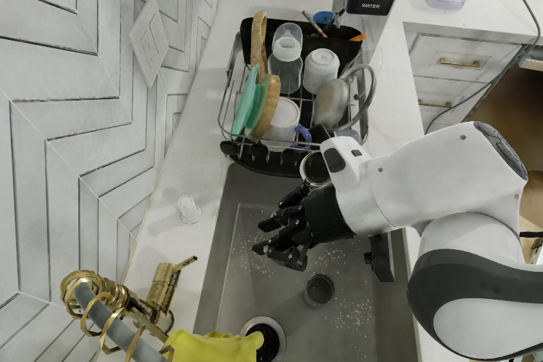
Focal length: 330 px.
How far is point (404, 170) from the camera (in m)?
0.34
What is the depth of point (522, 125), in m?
1.54
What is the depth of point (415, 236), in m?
0.69
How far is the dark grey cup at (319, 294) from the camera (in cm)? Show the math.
Real span ≈ 8.2 cm
Edges: (319, 273), (319, 307)
Apparent span = 307 - 273 = 34 px
Depth = focal length * real span / apparent span = 330 * 8.2 / 34 = 79.6 cm
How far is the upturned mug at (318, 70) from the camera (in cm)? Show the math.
Real span ≈ 8.0 cm
Edges: (304, 69), (337, 73)
Apparent span = sqrt((337 - 304)^2 + (73 - 69)^2) = 33 px
Depth = focal length * real span / apparent span = 330 * 8.0 / 33 = 80.0 cm
